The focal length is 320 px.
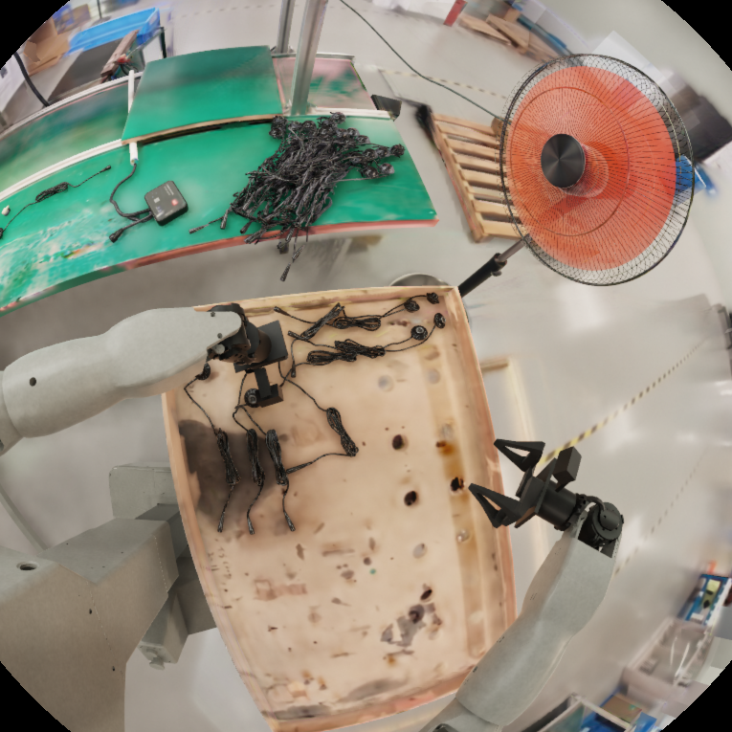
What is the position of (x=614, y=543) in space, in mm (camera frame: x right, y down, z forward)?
(370, 263, 330)

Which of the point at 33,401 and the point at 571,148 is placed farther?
the point at 571,148

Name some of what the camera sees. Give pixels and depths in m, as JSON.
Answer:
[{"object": "black cable", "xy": [341, 428], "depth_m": 0.657}, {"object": "standing fan", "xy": [574, 187], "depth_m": 0.451}, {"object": "green flat board", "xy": [171, 91], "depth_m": 0.569}, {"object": "black control box", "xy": [168, 203], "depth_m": 0.529}]

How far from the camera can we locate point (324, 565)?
1.967ft

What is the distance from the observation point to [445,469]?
71.5cm

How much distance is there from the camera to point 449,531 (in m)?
0.68

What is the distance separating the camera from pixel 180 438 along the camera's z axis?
0.58 meters

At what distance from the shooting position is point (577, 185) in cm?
45.1

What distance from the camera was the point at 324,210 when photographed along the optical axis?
631mm

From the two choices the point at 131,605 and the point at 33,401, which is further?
the point at 131,605

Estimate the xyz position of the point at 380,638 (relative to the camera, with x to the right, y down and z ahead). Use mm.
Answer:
(34, 646, 577)

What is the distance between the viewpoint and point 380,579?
2.026ft

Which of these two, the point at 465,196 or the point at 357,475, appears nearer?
the point at 357,475

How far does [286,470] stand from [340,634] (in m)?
0.42

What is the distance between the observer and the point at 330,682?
51.7cm

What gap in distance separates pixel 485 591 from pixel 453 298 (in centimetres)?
77.3

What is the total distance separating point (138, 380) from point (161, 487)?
31.32 inches

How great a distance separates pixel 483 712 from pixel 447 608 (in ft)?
1.50
